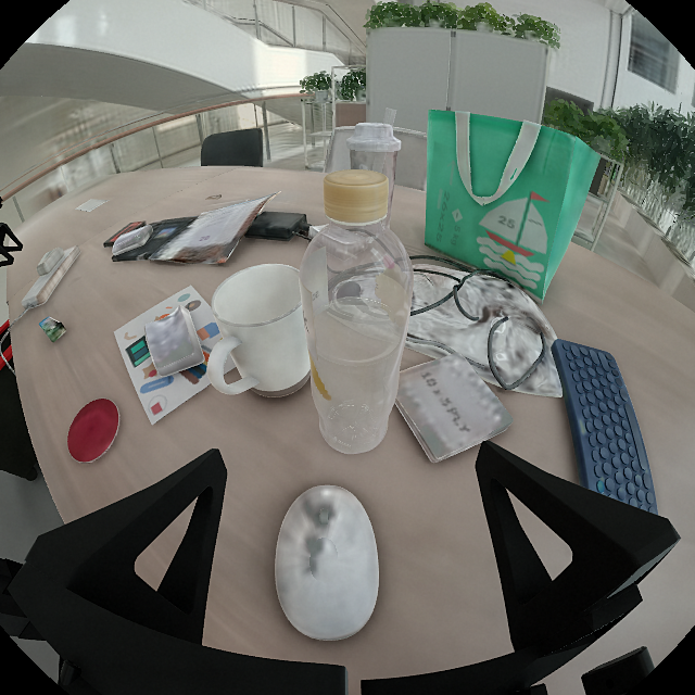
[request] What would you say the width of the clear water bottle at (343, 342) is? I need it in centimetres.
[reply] 5.7
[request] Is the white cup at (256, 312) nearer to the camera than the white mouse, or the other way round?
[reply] white mouse
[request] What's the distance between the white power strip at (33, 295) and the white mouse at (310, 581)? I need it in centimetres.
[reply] 81.7
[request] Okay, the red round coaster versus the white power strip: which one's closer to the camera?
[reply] red round coaster
